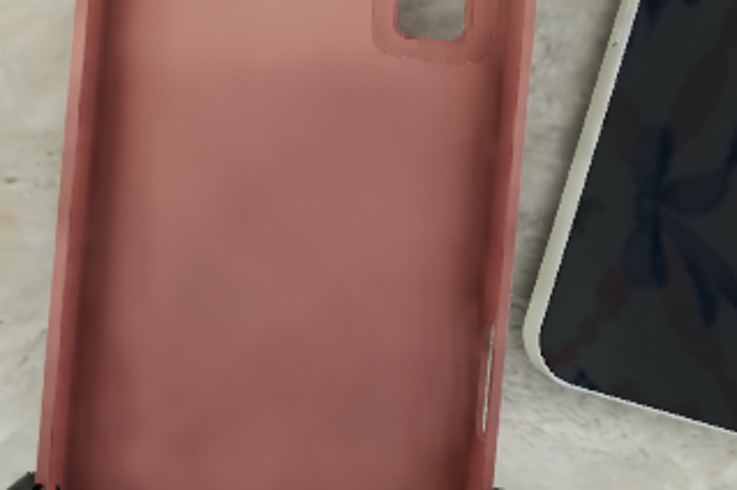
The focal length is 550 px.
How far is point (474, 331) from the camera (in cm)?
9.9
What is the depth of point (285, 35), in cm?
9.7
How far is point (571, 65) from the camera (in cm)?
13.5
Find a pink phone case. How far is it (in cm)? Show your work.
Position in the image: (232, 313)
Edge pixels: (58, 204), (514, 243)
Apparent span = sqrt((514 - 58)^2 + (243 - 204)^2) = 458 px
Physical span ≈ 7.5 cm
Distance = focal length * physical span / apparent span = 550 * 7.5 / 458 = 9.0 cm
